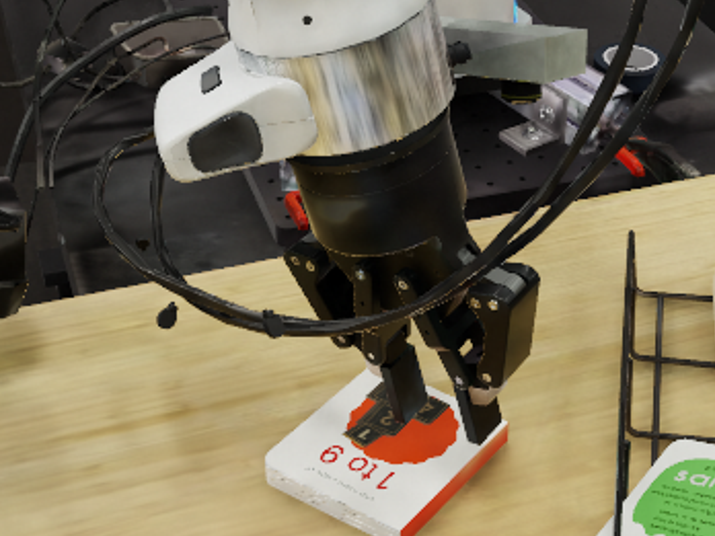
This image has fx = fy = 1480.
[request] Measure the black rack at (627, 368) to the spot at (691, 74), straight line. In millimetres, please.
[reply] 565
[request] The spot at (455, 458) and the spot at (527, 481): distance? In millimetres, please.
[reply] 40
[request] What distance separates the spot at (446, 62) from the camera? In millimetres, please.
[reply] 635
